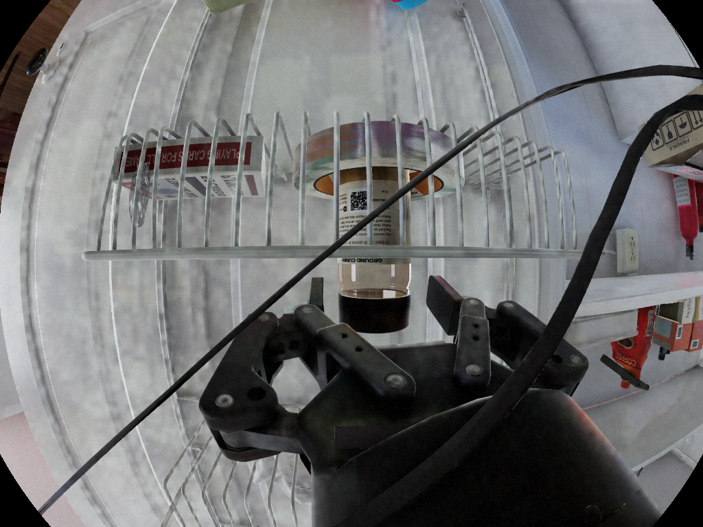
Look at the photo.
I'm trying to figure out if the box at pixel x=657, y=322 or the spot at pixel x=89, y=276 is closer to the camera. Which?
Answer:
The spot at pixel x=89, y=276
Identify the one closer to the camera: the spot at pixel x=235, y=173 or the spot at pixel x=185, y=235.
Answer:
The spot at pixel x=235, y=173
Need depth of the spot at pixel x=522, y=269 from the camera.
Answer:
9.5 inches
